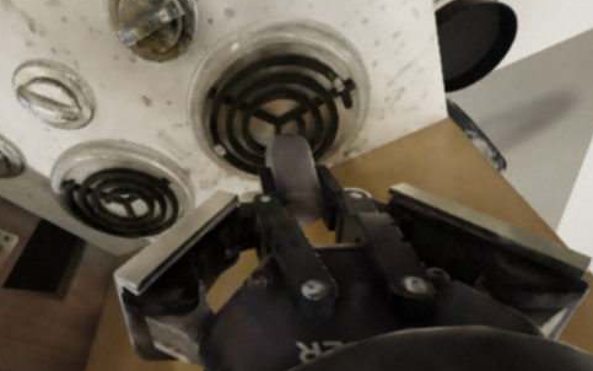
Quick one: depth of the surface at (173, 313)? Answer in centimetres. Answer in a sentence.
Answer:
The scene depth at the surface at (173, 313) is 7.2 cm.
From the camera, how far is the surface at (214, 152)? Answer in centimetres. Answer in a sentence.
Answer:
The camera sees the surface at (214, 152) at a depth of 22.4 cm.
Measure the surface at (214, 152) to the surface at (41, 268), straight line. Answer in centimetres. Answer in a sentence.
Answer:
A string stretched from the surface at (214, 152) to the surface at (41, 268) would measure 21.8 cm.
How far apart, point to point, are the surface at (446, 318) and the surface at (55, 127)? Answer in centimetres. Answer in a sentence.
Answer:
The vector from the surface at (446, 318) to the surface at (55, 127) has a length of 25.5 cm.
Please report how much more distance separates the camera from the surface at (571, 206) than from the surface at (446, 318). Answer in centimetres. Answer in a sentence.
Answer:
The camera's distance to the surface at (571, 206) is greater than its distance to the surface at (446, 318) by 144.5 cm.
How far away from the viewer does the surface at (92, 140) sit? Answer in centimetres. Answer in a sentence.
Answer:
The surface at (92, 140) appears at a camera distance of 20.5 cm.
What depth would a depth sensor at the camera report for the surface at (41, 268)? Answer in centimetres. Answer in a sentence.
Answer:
The z-distance from the camera to the surface at (41, 268) is 23.9 cm.
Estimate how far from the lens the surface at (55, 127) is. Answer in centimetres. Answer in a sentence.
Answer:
From where the picture was taken, the surface at (55, 127) is about 18.5 cm away.
